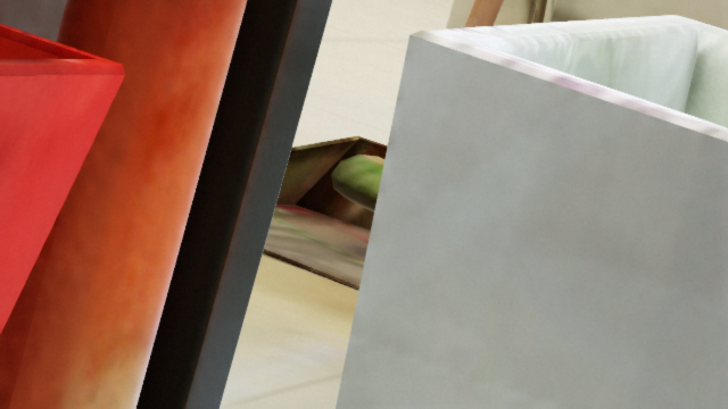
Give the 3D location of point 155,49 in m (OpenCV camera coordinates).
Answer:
(-0.070, -0.052, 0.976)

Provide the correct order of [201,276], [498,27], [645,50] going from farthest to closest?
[645,50]
[498,27]
[201,276]

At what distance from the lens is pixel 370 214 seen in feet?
8.164

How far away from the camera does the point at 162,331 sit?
1.067 m

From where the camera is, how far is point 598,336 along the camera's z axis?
128.6 cm

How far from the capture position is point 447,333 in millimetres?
1308

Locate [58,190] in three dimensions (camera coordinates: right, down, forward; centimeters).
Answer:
(-9.5, -0.4, 91.4)

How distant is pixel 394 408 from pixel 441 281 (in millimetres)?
63

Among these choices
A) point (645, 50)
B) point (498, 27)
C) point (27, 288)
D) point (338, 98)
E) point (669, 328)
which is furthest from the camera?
point (338, 98)

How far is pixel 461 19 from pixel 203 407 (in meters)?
1.422

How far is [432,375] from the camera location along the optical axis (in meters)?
1.312

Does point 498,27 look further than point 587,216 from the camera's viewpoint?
Yes

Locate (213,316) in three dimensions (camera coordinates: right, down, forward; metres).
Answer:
(-0.055, 0.041, 1.065)

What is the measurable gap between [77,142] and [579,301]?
42.3cm

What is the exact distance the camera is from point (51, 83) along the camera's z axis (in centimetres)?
87.7

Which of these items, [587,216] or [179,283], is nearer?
[179,283]

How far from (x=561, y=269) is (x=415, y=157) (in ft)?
0.270

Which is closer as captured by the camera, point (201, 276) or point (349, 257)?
point (201, 276)

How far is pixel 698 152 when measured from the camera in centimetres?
126.3

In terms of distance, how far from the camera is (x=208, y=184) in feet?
3.468

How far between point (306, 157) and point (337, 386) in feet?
1.907

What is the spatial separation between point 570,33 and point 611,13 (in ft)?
3.076

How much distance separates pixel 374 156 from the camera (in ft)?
7.850
